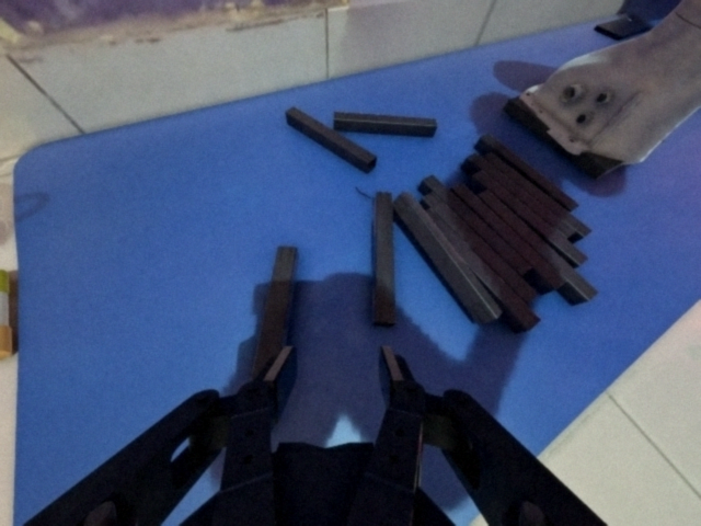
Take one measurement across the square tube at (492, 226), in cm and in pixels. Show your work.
Physical size ≈ 16.8 cm
Opposite edges: (453, 187), (555, 290)
Apparent size = sqrt((555 - 453)^2 + (290 - 187)^2) = 145 px
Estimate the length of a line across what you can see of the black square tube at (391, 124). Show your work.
Physical size ≈ 16.9 cm
Opposite edges: (333, 121), (436, 128)
Apparent size = sqrt((436 - 333)^2 + (128 - 121)^2) = 103 px
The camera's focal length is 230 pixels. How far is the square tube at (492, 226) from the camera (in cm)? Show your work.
Distance from the camera = focal length * physical size / apparent size = 230 * 16.8 / 145 = 26.6 cm
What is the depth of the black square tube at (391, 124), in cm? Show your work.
Distance from the camera = focal length * physical size / apparent size = 230 * 16.9 / 103 = 37.7 cm
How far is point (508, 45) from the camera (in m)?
0.569
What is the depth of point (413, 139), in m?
0.379
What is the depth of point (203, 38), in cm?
32.2
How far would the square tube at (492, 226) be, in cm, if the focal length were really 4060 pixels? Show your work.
Distance from the camera = focal length * physical size / apparent size = 4060 * 16.8 / 145 = 470.4 cm
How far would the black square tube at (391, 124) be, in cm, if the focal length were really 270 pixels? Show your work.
Distance from the camera = focal length * physical size / apparent size = 270 * 16.9 / 103 = 44.3 cm
